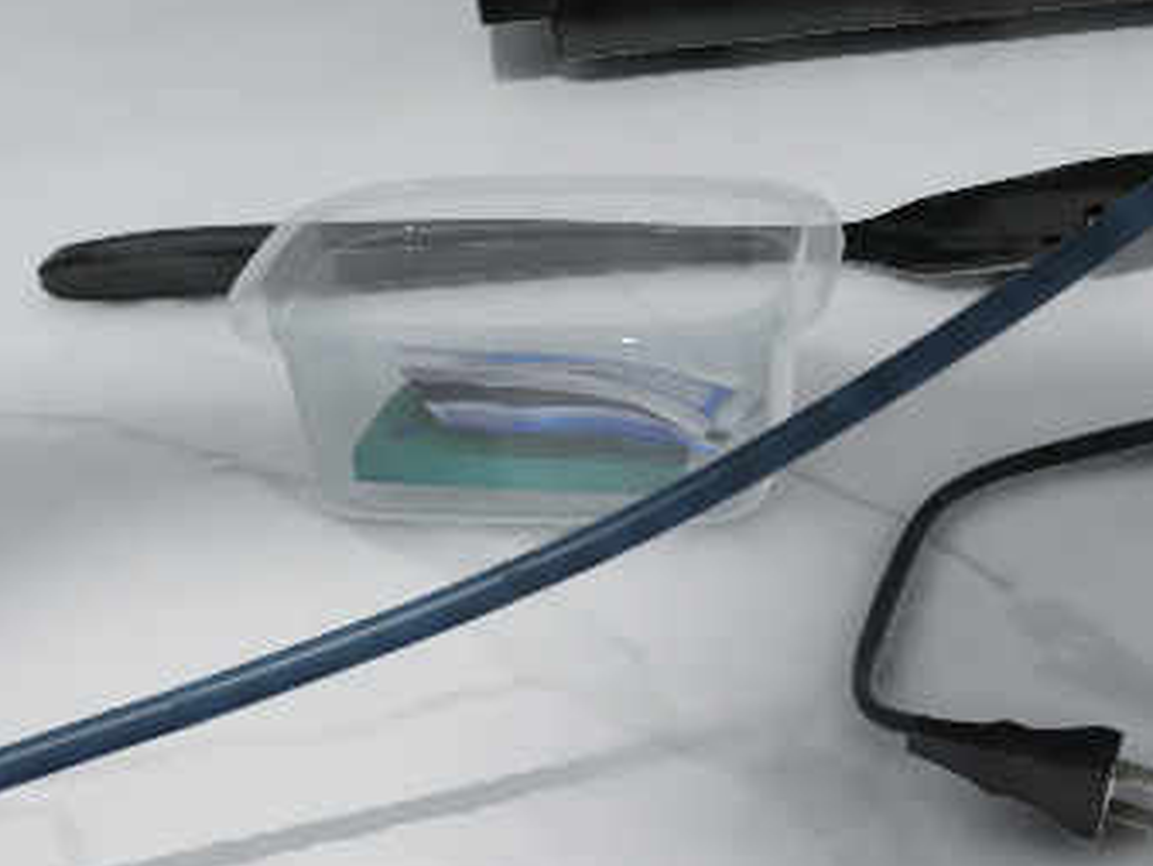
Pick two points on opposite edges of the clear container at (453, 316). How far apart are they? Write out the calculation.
Physical span ≈ 13.5 cm
Edge pixels: (260, 349), (792, 349)
Span in the image = 792 − 260 = 532 px
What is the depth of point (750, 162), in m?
0.94
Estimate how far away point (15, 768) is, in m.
0.54
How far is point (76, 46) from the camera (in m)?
1.12
